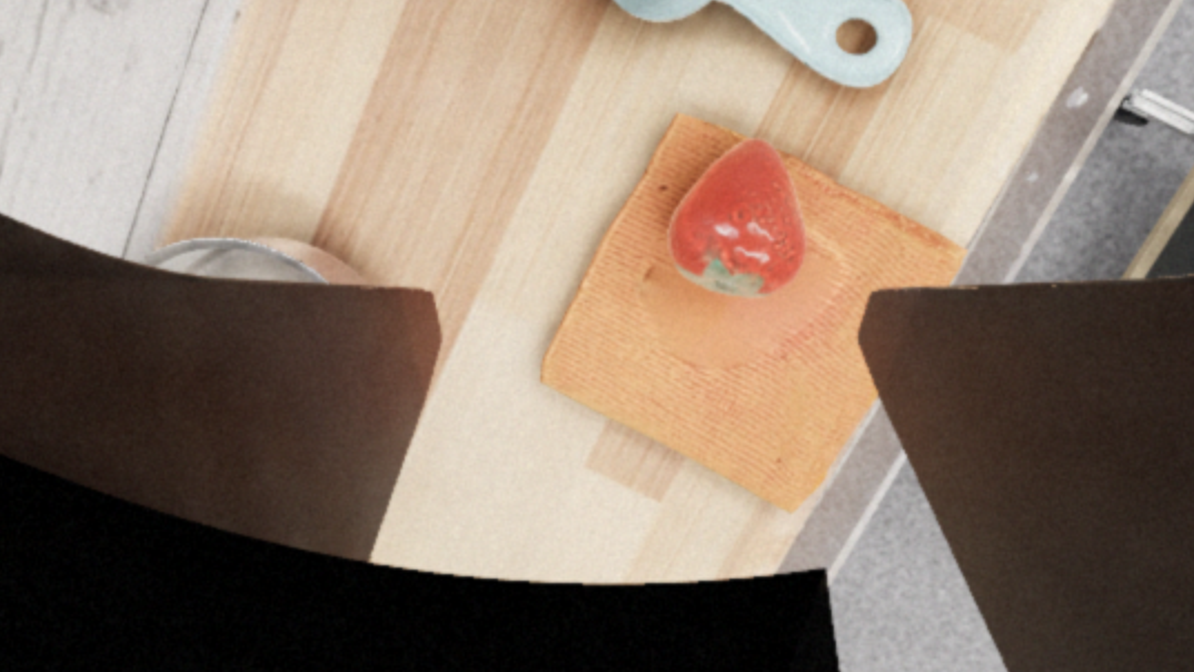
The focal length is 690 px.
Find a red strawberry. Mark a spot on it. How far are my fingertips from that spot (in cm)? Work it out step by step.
Where the fingertips would meet: pixel (650, 312), depth ≈ 11.9 cm
Red strawberry: pixel (730, 252), depth ≈ 18.2 cm
Ahead = object depth - fingertip depth = 18.2 - 11.9 = 6.3 cm
Right of the fingertips ≈ 2.5 cm
Down from the fingertips ≈ -1.0 cm
Straight-line distance = √(ahead² + right² + down²) = √(6.3² + 2.5² + (-1.0)²) = 6.9 cm
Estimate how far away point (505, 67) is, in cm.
22.5
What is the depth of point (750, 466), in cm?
23.4
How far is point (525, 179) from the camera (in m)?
0.23
